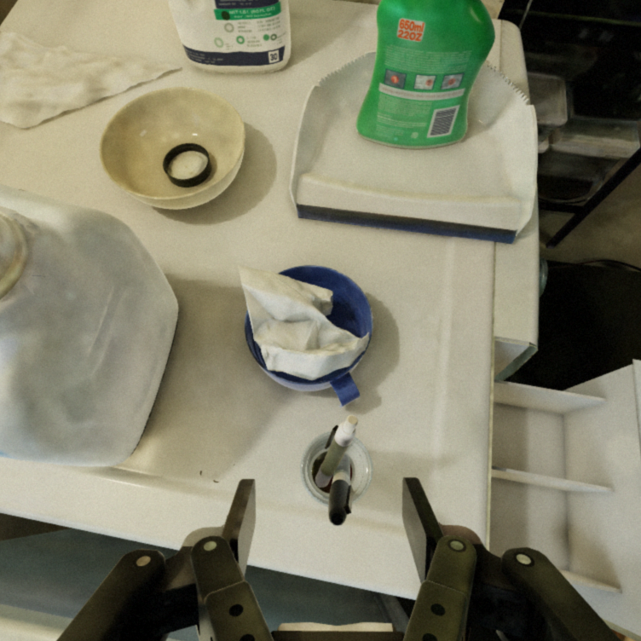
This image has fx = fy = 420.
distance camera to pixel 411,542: 16 centimetres
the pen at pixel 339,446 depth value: 24 centimetres
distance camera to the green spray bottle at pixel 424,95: 41 centimetres
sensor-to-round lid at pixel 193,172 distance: 45 centimetres
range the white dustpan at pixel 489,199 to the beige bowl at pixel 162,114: 36 centimetres
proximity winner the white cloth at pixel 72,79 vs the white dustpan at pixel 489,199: the white dustpan
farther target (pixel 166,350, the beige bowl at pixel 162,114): the beige bowl at pixel 162,114
